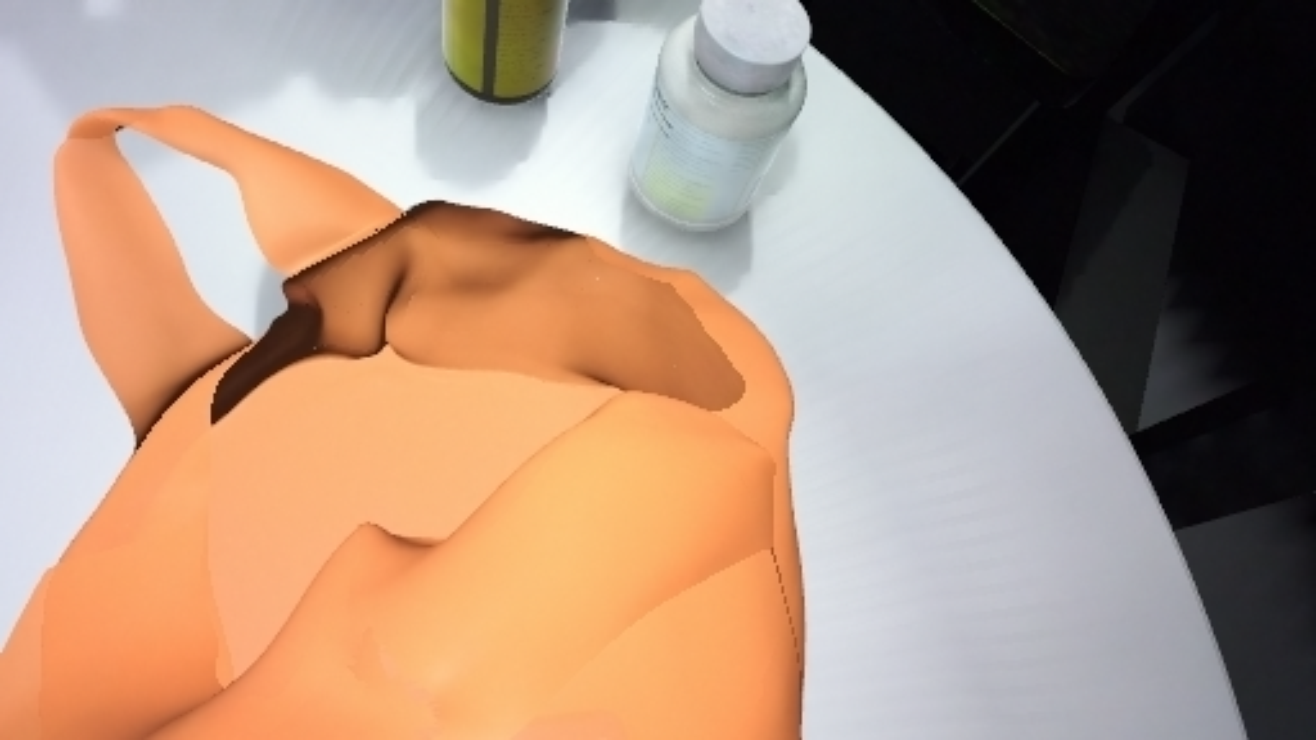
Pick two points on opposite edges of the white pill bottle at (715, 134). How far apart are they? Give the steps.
Real size ≈ 5.2 cm
Edges: (645, 105), (773, 158)
Size in the image = √((773 − 645)² + (158 − 105)²) = 139 px
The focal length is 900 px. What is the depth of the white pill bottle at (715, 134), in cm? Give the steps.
Depth = focal length × real size ÷ size in the image = 900 × 5.2 ÷ 139 = 33.7 cm
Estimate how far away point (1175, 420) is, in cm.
130.9
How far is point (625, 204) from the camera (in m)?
0.381
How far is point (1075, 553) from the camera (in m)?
0.361
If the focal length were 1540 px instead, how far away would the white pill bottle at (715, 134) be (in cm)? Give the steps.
Depth = focal length × real size ÷ size in the image = 1540 × 5.2 ÷ 139 = 57.6 cm
